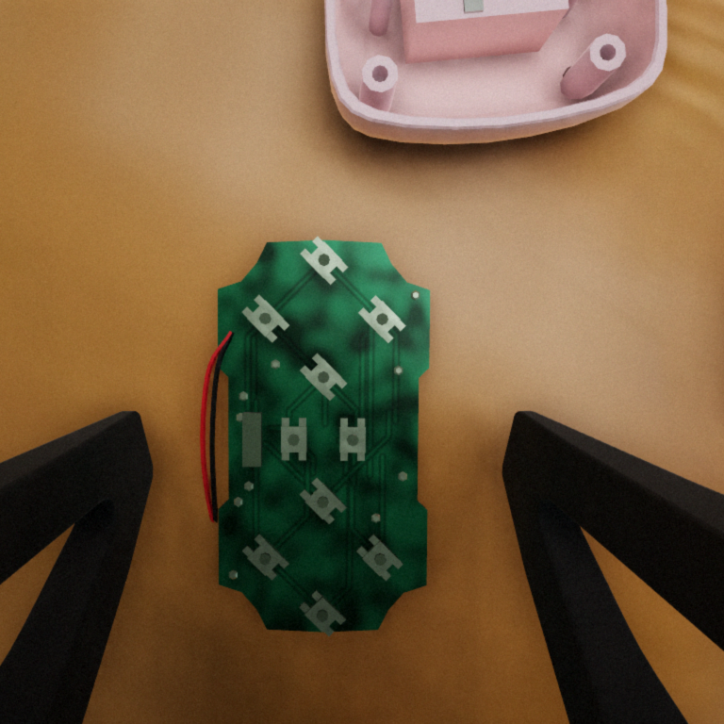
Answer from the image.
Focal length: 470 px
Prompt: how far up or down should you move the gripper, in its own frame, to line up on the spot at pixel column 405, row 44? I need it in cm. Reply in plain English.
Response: For the arm to point straight at the spot at pixel column 405, row 44, its up/down shift in gripper coordinates is 6.0 centimetres up.

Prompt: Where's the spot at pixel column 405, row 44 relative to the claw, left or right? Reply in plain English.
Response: Compared with the jaws, the spot at pixel column 405, row 44 is off to the right.

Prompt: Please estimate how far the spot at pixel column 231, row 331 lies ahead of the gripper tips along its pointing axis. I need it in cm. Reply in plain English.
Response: To be level with the spot at pixel column 231, row 331, the gripper must still advance 1.4 centimetres.

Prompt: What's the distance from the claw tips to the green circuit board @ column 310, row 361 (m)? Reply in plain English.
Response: The separation between the fingertips and the green circuit board @ column 310, row 361 measures 0.015 metres.

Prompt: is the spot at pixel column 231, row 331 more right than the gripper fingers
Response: No.

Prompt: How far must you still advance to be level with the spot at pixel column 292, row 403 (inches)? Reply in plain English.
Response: In the pointing direction, the distance still to close between the jaws and the spot at pixel column 292, row 403 is 0.3 inches.

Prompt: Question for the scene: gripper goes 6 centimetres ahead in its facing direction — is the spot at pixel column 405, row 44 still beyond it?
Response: No.

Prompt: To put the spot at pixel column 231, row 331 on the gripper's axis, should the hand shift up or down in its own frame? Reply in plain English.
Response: In the gripper frame, the vertical direction toward the spot at pixel column 231, row 331 is up.

